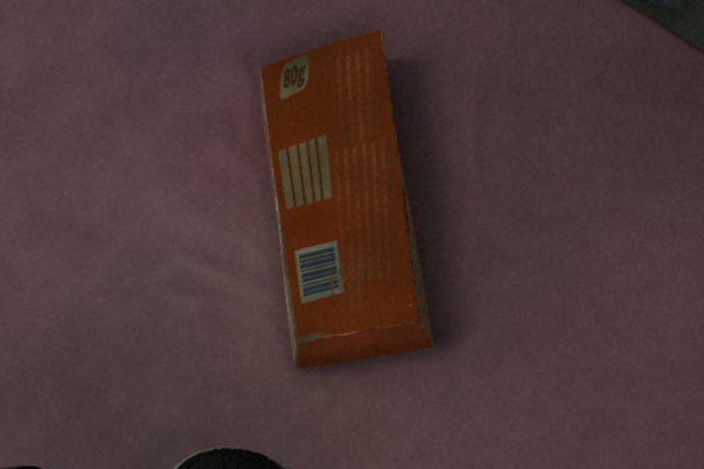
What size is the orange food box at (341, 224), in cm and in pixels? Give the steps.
Actual size ≈ 21.7 cm
Edges: (312, 49), (365, 359)
Apparent size = √((365 - 312)² + (359 - 49)²) = 314 px
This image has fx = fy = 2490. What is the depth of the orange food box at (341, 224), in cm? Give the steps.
Depth = focal length × actual size / apparent size = 2490 × 21.7 / 314 = 172.1 cm
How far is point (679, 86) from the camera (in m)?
1.714
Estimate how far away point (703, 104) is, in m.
1.708
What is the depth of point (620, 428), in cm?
163.3
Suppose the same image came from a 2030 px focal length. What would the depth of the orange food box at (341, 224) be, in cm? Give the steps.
Depth = focal length × actual size / apparent size = 2030 × 21.7 / 314 = 140.3 cm
